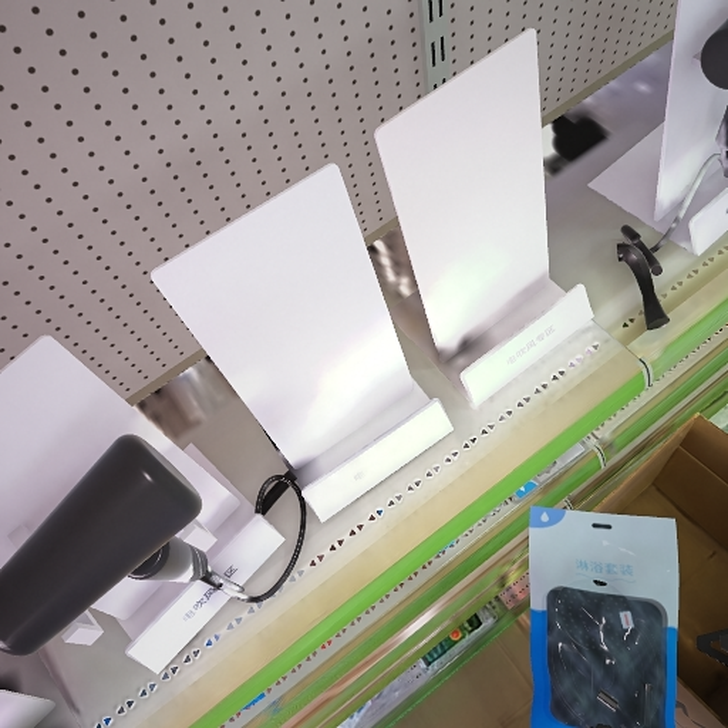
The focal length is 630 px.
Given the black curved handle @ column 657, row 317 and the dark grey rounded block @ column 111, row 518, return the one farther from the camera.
black curved handle

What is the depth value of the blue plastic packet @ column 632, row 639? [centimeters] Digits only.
70.1

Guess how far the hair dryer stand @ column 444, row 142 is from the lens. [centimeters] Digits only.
52.2

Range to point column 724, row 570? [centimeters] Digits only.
146.7

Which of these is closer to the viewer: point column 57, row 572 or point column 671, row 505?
point column 57, row 572

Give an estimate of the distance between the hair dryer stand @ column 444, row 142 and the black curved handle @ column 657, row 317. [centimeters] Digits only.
32.1

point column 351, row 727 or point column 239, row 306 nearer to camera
point column 239, row 306

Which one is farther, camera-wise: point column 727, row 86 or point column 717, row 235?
point column 717, row 235

